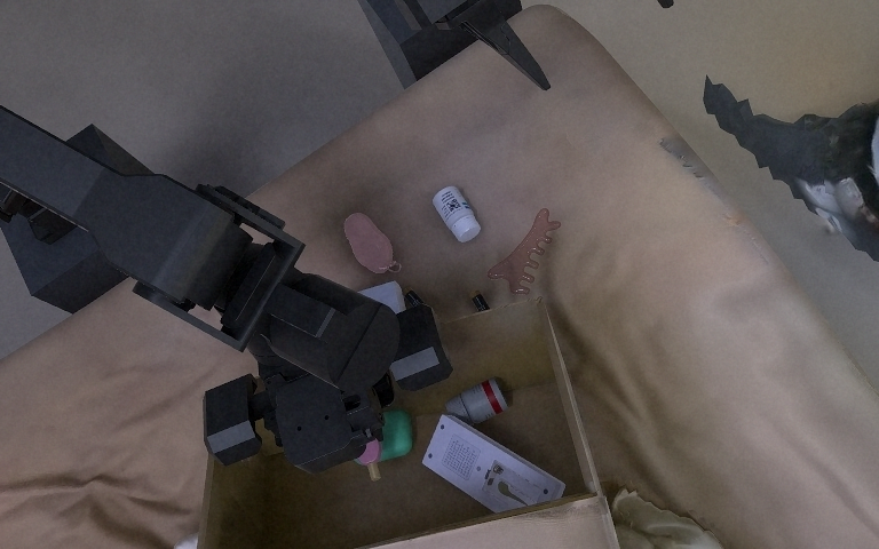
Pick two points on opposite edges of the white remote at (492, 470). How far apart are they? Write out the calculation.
True size ≈ 4.7 cm
Edges: (475, 499), (506, 448)
Size in the image = √((506 - 475)² + (499 - 448)²) = 60 px
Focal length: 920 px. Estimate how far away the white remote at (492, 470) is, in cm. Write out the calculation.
Distance = focal length × true size / size in the image = 920 × 4.7 / 60 = 72.1 cm
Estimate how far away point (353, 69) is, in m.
1.48
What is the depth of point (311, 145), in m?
1.45
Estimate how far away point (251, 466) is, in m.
0.80
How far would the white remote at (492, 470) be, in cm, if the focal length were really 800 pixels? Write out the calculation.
Distance = focal length × true size / size in the image = 800 × 4.7 / 60 = 62.7 cm
